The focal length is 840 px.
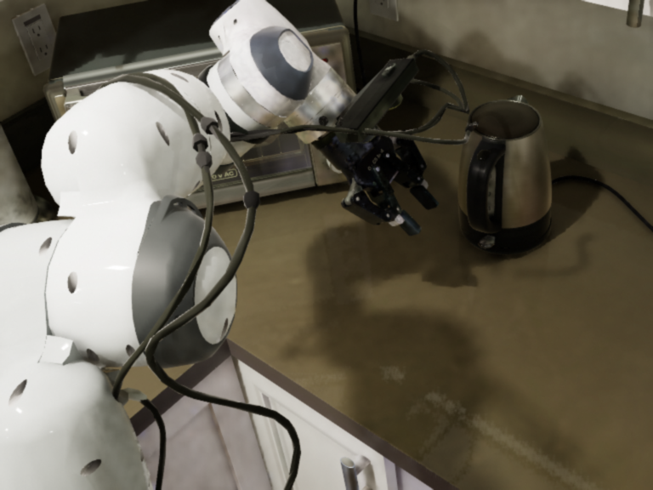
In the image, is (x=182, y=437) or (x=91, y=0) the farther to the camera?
(x=91, y=0)

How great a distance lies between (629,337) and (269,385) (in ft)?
1.635

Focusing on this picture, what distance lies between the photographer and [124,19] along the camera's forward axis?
1.367 m

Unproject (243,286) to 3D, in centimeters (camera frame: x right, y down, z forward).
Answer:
(-12.5, 6.2, 127.1)

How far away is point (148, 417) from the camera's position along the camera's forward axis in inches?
44.78

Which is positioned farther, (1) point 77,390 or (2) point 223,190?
(2) point 223,190

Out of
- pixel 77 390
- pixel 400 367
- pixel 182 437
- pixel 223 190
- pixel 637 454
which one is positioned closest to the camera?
pixel 77 390

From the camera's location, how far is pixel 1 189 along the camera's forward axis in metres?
1.339

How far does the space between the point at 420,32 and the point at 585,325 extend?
636 mm

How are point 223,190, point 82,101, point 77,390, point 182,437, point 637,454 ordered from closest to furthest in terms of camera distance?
point 77,390
point 82,101
point 637,454
point 182,437
point 223,190

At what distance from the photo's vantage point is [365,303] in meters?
1.213

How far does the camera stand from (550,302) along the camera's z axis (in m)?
1.169

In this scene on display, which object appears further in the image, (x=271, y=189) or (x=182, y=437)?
(x=271, y=189)

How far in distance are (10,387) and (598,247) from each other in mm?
924

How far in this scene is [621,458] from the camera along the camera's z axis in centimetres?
97.6

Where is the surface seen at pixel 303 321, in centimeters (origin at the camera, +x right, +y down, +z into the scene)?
(-3.2, 10.9, 120.1)

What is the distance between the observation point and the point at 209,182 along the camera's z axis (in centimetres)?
55.1

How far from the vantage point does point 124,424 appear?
57.5cm

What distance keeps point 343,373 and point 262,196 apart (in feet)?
1.372

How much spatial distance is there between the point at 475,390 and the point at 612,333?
0.674 ft

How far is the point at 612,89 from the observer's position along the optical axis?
1.294 metres

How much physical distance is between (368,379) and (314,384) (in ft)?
0.237

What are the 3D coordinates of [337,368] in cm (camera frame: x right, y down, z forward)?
(1.5, 16.6, 112.8)
